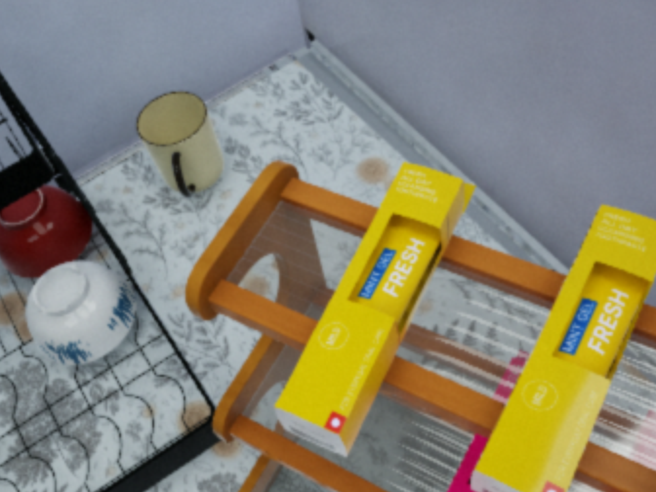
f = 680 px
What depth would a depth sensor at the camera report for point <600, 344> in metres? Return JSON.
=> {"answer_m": 0.320}
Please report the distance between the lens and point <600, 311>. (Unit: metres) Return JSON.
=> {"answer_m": 0.331}
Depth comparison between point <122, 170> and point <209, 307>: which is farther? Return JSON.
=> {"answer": "point <122, 170>"}
